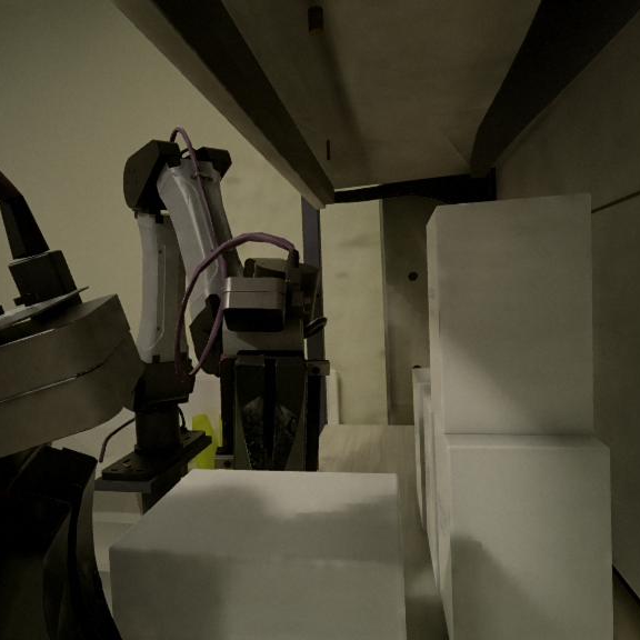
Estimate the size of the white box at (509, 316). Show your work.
Actual size ≈ 14.7 cm
Endpoints: (508, 200), (512, 434)
Apparent size = √((512 − 508)² + (434 − 200)²) = 234 px
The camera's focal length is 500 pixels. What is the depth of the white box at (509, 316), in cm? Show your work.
Depth = focal length × actual size ÷ apparent size = 500 × 14.7 ÷ 234 = 31.4 cm
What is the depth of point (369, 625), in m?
0.18
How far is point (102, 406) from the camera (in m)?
0.11
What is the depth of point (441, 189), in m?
0.84
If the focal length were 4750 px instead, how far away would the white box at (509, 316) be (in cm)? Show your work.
Depth = focal length × actual size ÷ apparent size = 4750 × 14.7 ÷ 234 = 298.4 cm
